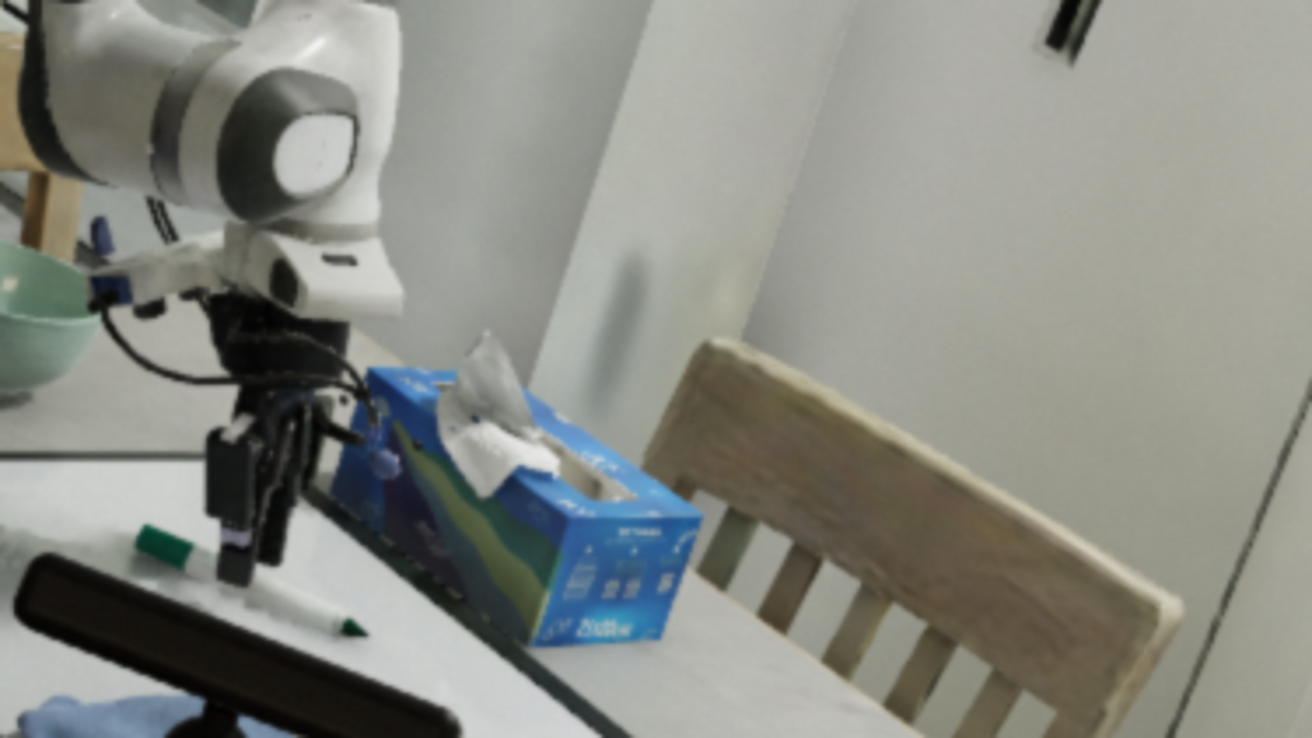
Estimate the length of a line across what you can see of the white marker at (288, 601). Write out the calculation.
Actual size ≈ 11.8 cm
Endpoints: (189, 557), (366, 636)
Size in the image = √((366 - 189)² + (636 - 557)²) = 194 px
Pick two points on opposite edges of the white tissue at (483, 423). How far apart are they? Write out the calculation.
Actual size ≈ 6.0 cm
Endpoints: (443, 443), (526, 402)
Size in the image = √((526 - 443)² + (443 - 402)²) = 93 px
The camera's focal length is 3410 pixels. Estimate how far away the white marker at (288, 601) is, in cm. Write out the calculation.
Depth = focal length · actual size / size in the image = 3410 · 11.8 / 194 = 207.4 cm
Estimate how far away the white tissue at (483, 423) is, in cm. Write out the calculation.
Depth = focal length · actual size / size in the image = 3410 · 6.0 / 93 = 220.0 cm
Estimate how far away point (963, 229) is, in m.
3.783
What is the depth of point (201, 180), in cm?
185.7
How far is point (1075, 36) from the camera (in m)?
3.664
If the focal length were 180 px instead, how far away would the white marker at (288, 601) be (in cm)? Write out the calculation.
Depth = focal length · actual size / size in the image = 180 · 11.8 / 194 = 10.9 cm
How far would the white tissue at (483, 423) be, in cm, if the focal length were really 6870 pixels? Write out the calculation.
Depth = focal length · actual size / size in the image = 6870 · 6.0 / 93 = 443.2 cm
